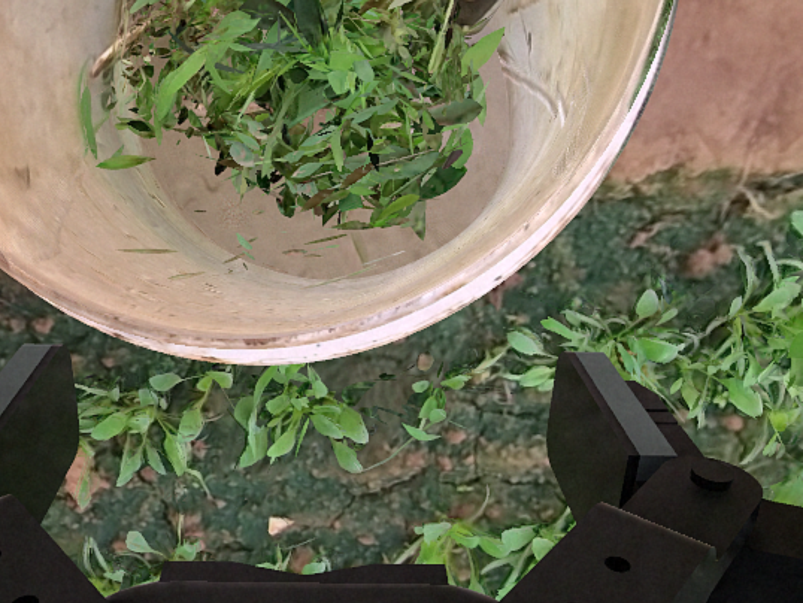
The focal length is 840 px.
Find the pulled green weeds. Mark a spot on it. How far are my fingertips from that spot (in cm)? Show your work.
Where the fingertips would meet: pixel (313, 381), depth: about 15.6 cm
Pulled green weeds: pixel (396, 158), depth: about 45.4 cm
Ahead = object depth - fingertip depth = 45.4 - 15.6 = 29.8 cm
Right of the fingertips: about 4.0 cm
Down from the fingertips: about -11.1 cm
Straight-line distance = sqrt(ahead^2 + right^2 + down^2) = sqrt(29.8^2 + 4.0^2 + (-11.1)^2) = 32.1 cm
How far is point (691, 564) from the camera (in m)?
0.08
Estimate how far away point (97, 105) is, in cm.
44.3
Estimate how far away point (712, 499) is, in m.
0.10
